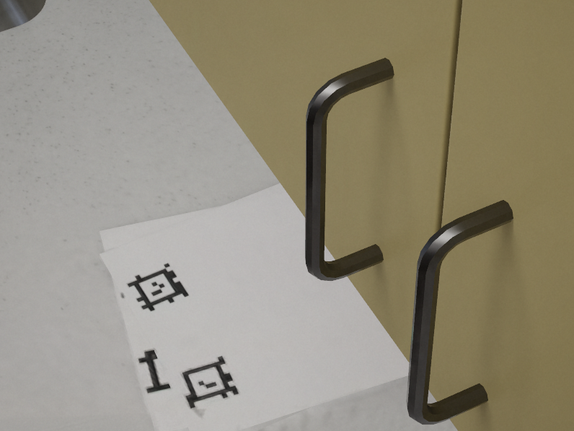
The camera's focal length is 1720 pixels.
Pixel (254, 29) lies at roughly 75 cm from the camera.
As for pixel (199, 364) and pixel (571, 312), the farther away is pixel (199, 364).
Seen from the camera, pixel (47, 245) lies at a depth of 142 cm.
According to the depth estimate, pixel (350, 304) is 138 cm from the camera.
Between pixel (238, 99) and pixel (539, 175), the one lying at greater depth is pixel (238, 99).
